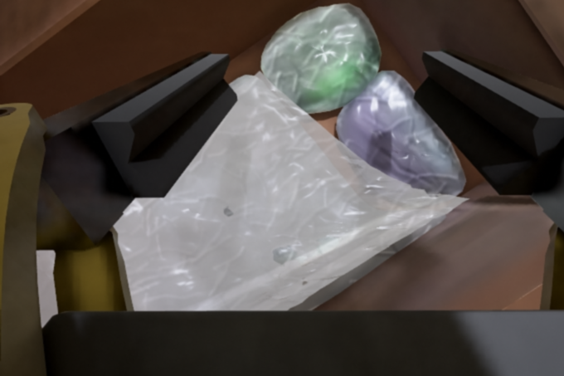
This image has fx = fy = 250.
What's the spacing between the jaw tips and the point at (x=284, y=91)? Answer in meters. ~0.058 meters
